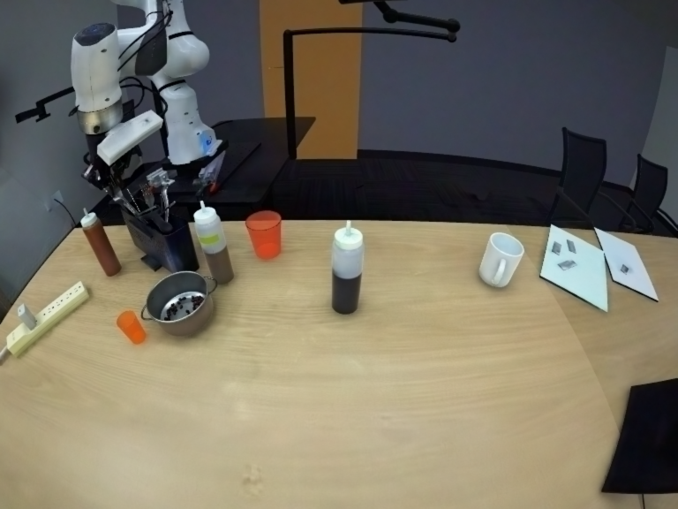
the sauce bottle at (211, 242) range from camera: 0.481m
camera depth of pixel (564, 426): 0.308m
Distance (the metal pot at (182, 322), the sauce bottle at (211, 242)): 0.147m
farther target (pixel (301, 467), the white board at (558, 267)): the white board at (558, 267)
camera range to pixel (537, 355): 0.417m
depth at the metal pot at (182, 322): 0.417m
